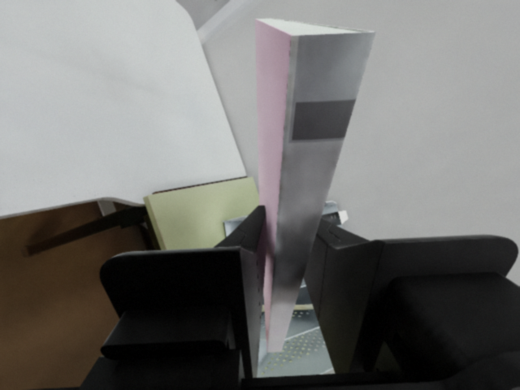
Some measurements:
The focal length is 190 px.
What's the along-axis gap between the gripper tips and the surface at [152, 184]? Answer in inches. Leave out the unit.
9.1
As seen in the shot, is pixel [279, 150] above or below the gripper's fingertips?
Above.
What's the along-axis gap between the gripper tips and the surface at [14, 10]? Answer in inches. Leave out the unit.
9.0
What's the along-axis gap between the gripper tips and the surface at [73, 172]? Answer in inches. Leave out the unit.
5.9
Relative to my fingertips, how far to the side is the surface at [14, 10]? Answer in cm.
left: 32.2
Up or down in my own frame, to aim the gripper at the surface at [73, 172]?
down
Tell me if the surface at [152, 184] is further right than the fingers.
No.
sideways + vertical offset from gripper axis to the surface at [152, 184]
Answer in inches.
left: 7.9; down: 2.6
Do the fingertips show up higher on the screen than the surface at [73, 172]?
No.
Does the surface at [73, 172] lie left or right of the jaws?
left
